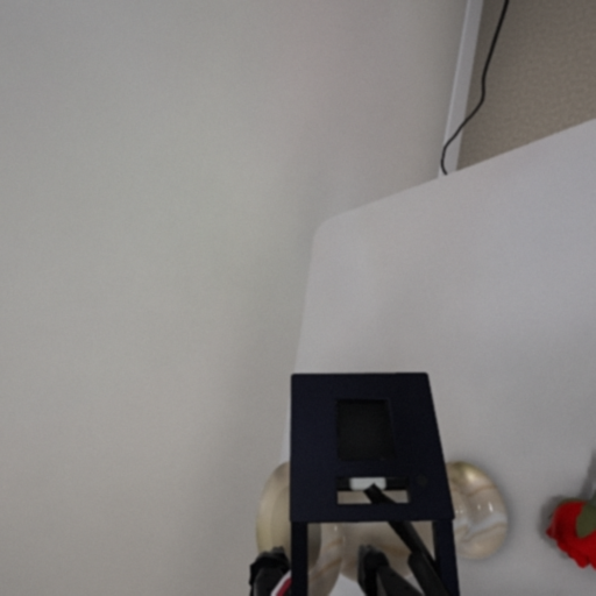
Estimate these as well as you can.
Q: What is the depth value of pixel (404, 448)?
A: 11.1 cm or so.
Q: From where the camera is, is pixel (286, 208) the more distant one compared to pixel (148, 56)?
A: yes
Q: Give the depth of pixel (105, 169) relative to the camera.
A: Depth: 69.3 cm.
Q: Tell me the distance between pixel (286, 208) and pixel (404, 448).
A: Approximately 87.6 cm.
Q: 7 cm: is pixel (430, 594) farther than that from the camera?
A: yes
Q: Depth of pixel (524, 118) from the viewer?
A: Estimated at 124.4 cm.
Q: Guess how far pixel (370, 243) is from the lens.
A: Depth: 51.8 cm.
